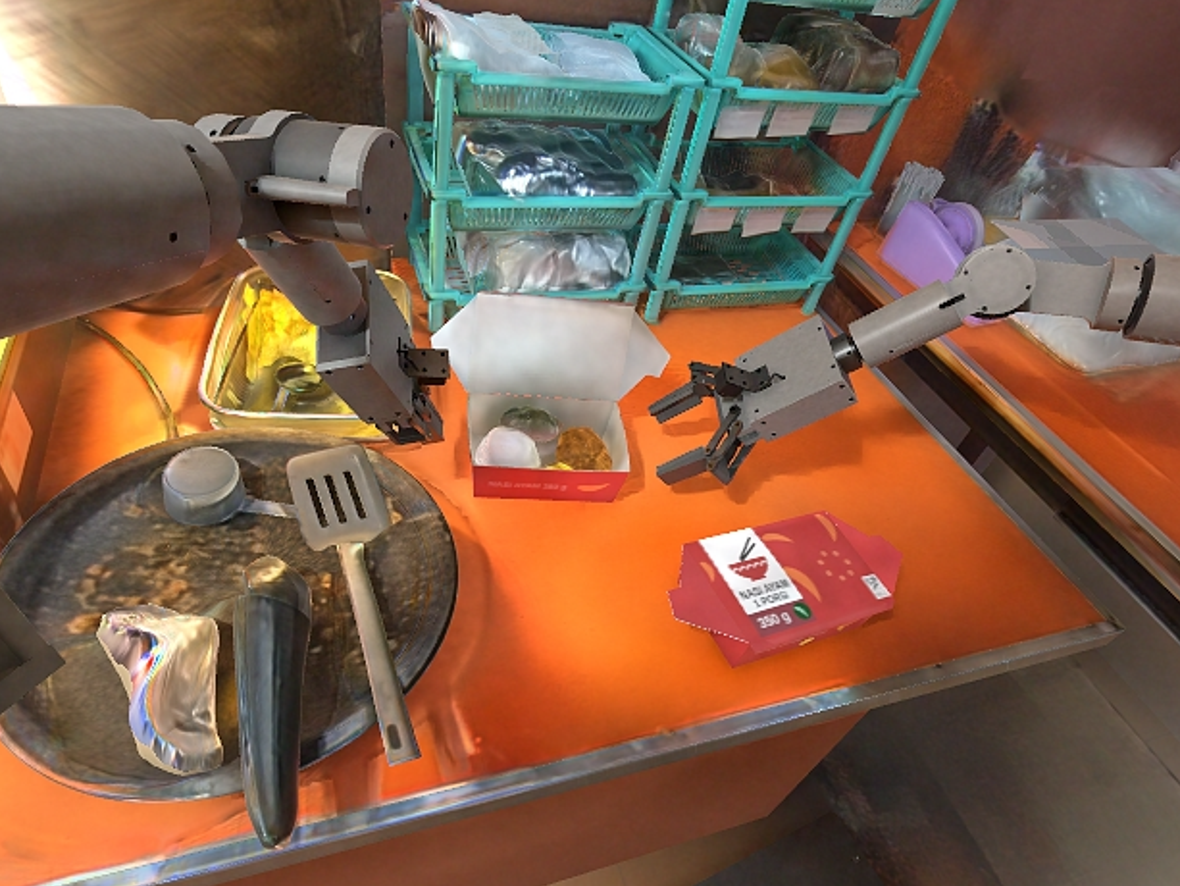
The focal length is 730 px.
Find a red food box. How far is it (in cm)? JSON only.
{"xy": [759, 582], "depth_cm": 66.3}
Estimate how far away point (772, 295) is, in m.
1.114
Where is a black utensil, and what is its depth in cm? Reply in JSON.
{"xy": [274, 707], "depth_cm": 47.2}
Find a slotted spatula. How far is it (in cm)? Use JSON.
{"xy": [351, 563], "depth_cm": 62.1}
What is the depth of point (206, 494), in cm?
62.4
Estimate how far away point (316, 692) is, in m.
0.546
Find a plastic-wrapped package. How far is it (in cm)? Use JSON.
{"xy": [491, 170], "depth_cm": 85.3}
